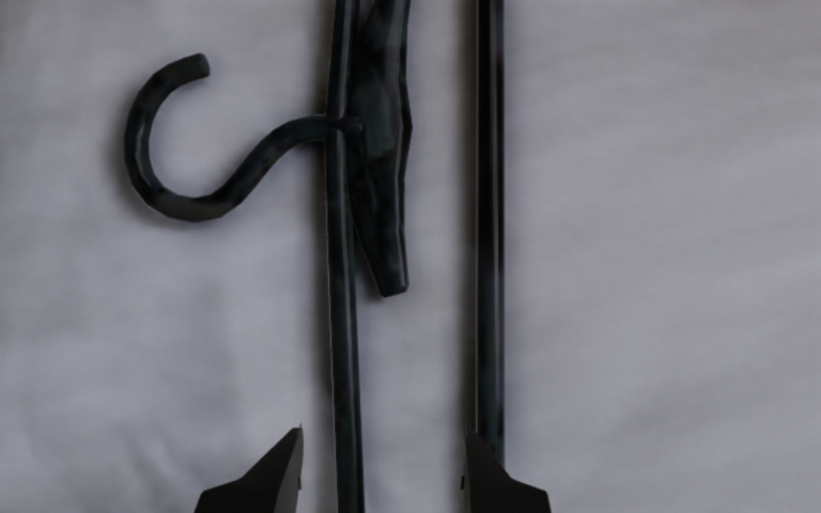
- The gripper tips — how far from the black plastic hanger near (368, 171)? Measure in mm.
- 83 millimeters
- Is the point at (677, 255) located at the right of the gripper, in this picture?
- Yes
- Check the distance from my fingertips to the point at (574, 424). Measure in mm.
- 66 millimeters
- Camera view: the point at (765, 75) left or right of the gripper?
- Right
- What vertical jog, in the gripper's own frame, puts the fingertips in line with the point at (677, 255)? Measure in mm.
- 20 millimeters up
- To get the point at (765, 75) straight ahead of the gripper, up or down in its camera view?
- Up
